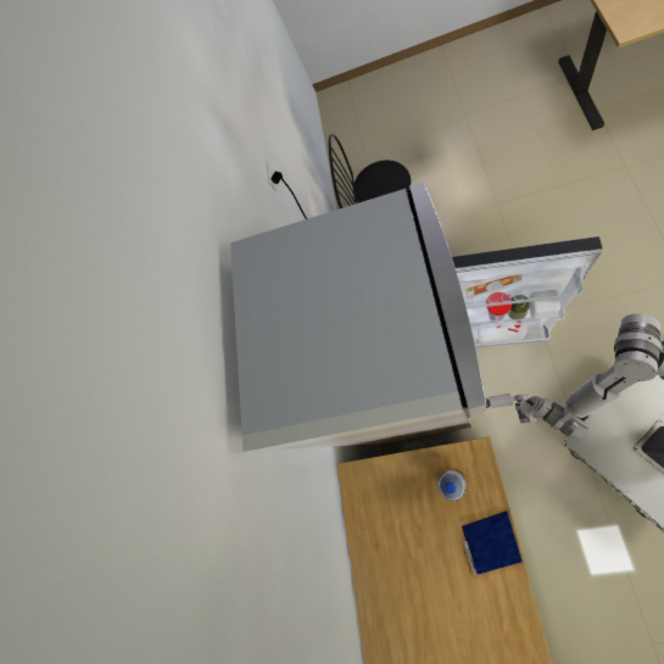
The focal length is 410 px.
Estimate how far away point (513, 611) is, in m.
1.34
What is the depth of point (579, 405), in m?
1.13
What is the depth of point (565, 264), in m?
1.42
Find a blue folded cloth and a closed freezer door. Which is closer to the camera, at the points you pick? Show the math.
Blue folded cloth: pixel (484, 551), depth: about 141.2 cm
Closed freezer door: pixel (462, 352), depth: about 87.4 cm
Comparison: 87.4 < 141.2
Closer to the camera: closed freezer door
